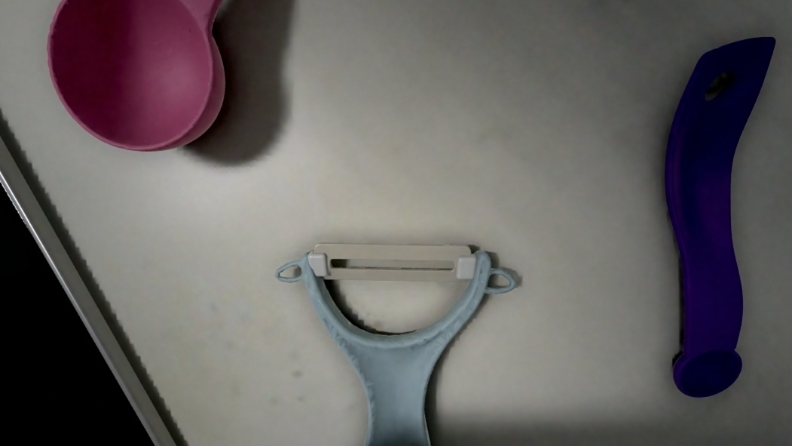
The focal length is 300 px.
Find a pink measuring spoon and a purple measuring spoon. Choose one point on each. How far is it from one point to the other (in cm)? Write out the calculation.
Pink measuring spoon: at (147, 70), depth ≈ 8.8 cm
Purple measuring spoon: at (699, 190), depth ≈ 9.1 cm
Difference across the image ≈ 17.1 cm
Depth difference = 9.1 - 8.8 = 0.3 cm
Distance = √(difference across the image² + depth difference²) = √(17.1² + 0.3²) = 17.1 cm
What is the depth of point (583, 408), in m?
0.108
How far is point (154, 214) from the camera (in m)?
0.100
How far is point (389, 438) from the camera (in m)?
0.105
